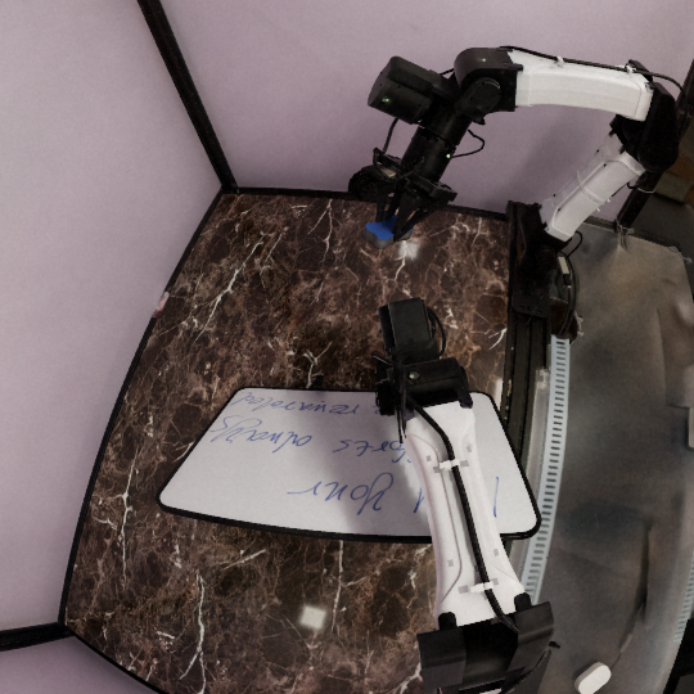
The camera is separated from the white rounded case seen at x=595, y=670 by 35.9 cm.
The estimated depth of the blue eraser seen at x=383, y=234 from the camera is 48.3 cm.
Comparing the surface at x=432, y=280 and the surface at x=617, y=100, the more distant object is the surface at x=432, y=280.
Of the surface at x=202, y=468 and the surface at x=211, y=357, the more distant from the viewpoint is the surface at x=211, y=357.
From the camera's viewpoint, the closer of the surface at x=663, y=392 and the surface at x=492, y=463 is the surface at x=492, y=463.
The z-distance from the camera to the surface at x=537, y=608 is 18.3 cm.
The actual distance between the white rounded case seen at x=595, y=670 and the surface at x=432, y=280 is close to 78.9 cm.
